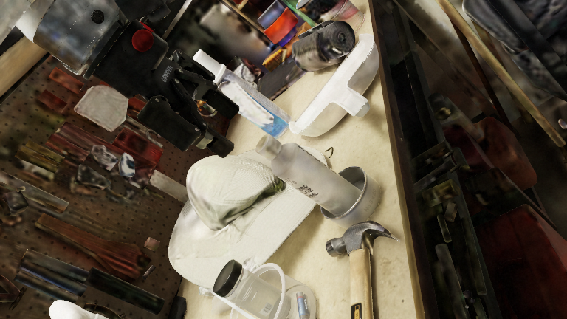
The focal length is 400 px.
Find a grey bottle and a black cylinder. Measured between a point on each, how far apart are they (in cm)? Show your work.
Grey bottle: pixel (311, 184), depth ≈ 52.9 cm
Black cylinder: pixel (308, 51), depth ≈ 90.6 cm
Offset across the image ≈ 27.6 cm
Depth offset = 90.6 − 52.9 = 37.7 cm
Straight-line distance = √(offset across the image² + depth offset²) = √(27.6² + 37.7²) = 46.7 cm
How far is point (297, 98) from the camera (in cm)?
101.3
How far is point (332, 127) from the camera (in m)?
0.780
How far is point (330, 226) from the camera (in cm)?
61.0
